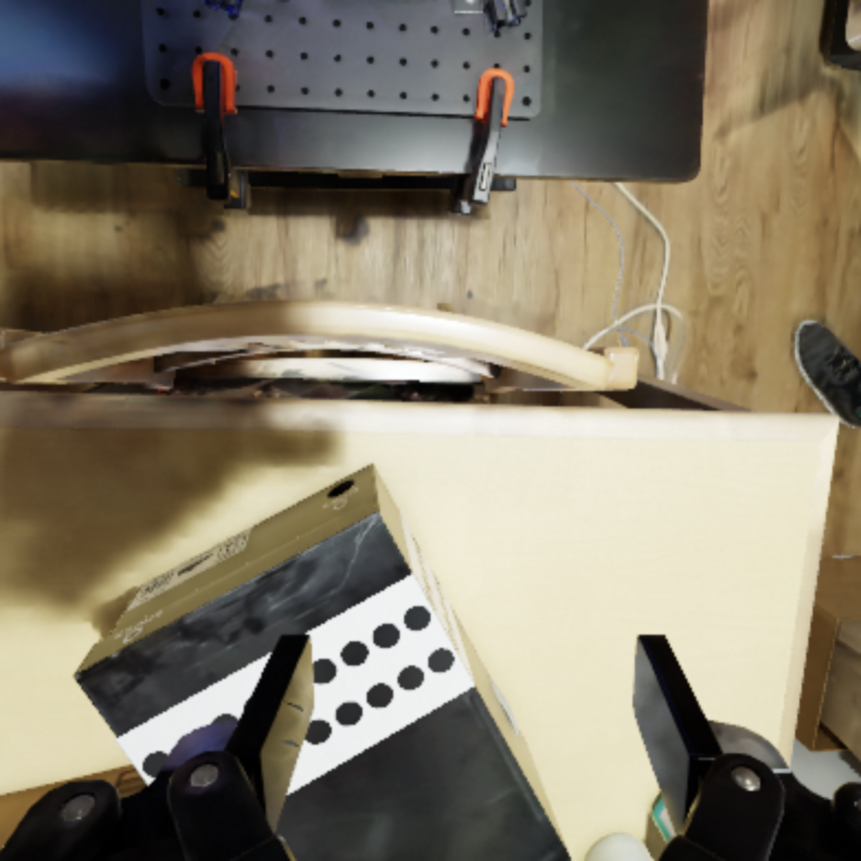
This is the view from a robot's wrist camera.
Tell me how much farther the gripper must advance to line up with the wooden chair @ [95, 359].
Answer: 26.1 centimetres
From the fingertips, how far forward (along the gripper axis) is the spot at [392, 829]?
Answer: 24.5 centimetres
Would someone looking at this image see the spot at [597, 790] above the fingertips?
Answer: no
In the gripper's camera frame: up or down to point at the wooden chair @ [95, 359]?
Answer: up
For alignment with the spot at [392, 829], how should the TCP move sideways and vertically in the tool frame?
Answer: 5.8 centimetres to the left, 33.5 centimetres down
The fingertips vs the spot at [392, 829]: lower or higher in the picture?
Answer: higher
